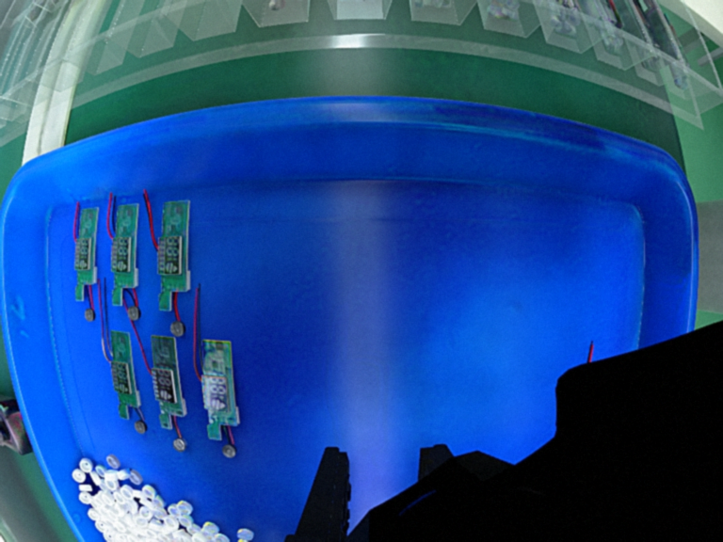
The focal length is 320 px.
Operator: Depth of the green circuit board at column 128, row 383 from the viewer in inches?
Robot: Maybe 4.2 inches.
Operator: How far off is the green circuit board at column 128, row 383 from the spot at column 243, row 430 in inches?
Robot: The distance is about 2.2 inches.
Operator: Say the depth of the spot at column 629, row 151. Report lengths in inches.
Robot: That's 3.3 inches.
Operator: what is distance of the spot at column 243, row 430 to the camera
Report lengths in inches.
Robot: It's about 4.4 inches away.
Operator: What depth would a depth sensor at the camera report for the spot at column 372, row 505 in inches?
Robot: 4.5 inches from the camera.
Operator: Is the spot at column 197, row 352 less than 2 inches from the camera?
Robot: Nope.
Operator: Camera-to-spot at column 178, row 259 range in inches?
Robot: Roughly 4.1 inches.
